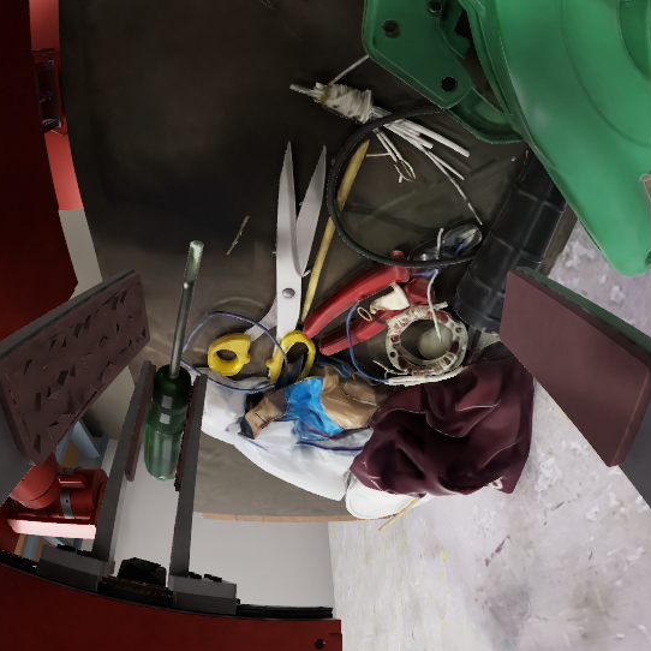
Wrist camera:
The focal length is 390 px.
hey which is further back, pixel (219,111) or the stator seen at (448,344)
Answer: the stator seen at (448,344)
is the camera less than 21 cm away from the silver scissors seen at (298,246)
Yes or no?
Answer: no
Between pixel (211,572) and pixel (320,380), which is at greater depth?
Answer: pixel (211,572)
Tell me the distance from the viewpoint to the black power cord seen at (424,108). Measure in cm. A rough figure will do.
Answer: about 26 cm
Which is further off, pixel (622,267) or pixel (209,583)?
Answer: pixel (622,267)
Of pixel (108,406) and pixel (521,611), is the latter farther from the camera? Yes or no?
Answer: no
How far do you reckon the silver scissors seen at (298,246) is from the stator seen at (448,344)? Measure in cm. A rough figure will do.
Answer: about 18 cm
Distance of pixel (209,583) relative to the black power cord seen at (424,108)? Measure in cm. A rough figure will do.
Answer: about 32 cm
